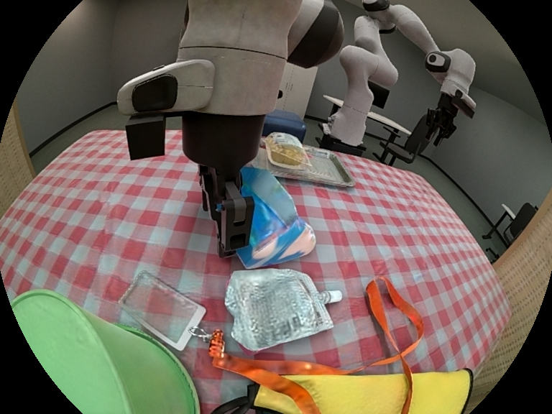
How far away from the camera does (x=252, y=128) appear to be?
14.4 cm

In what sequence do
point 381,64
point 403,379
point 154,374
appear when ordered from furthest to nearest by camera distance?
1. point 381,64
2. point 403,379
3. point 154,374

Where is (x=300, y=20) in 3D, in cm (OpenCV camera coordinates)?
(2.5, -19.1, 13.4)

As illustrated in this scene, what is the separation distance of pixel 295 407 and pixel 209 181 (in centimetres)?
22.7

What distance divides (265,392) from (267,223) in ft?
0.57

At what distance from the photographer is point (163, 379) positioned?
0.08m

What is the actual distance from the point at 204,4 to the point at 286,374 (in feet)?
0.99

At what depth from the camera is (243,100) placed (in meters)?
0.12

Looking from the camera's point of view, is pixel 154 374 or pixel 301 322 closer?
pixel 154 374

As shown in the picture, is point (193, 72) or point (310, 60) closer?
point (193, 72)

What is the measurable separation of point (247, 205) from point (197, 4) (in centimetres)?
15.8

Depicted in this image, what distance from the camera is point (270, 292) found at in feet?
0.64

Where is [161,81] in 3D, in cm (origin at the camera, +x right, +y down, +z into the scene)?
(-7.2, -7.8, 8.9)

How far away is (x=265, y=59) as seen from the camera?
102 millimetres

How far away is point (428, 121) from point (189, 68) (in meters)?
0.66

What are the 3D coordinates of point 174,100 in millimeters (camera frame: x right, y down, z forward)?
(-65, -69, 101)

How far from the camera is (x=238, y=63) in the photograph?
0.10m

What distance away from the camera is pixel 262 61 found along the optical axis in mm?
102

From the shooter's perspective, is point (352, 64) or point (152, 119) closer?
point (152, 119)

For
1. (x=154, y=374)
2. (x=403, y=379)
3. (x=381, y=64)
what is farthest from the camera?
(x=381, y=64)

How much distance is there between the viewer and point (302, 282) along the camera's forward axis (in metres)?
0.21

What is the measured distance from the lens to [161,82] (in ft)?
0.29

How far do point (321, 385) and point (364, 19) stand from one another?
106.4cm
